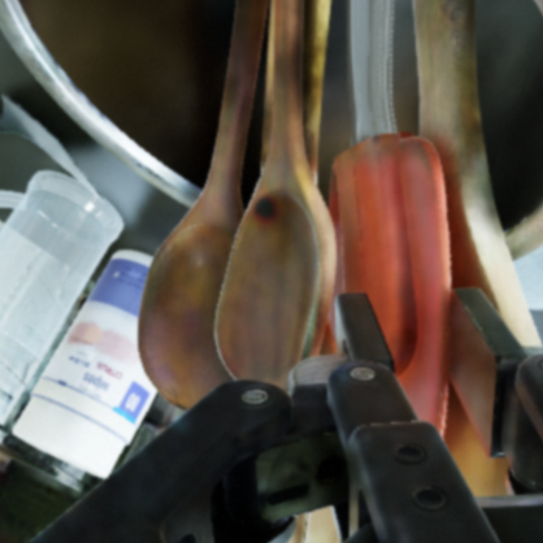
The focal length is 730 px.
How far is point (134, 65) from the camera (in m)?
0.216
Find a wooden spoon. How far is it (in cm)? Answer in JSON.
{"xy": [281, 292], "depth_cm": 20.4}
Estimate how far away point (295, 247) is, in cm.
20.2
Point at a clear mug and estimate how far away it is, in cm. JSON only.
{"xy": [58, 211], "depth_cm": 63.8}
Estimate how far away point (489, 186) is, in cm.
17.5
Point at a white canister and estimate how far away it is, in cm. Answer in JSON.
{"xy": [89, 450], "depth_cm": 67.6}
